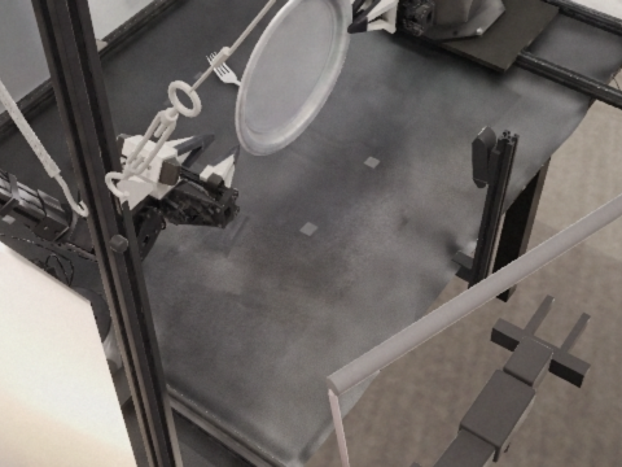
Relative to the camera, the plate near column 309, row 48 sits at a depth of 1.4 metres.
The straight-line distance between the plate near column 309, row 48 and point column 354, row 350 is 0.4 metres.
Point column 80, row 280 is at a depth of 1.4 metres.
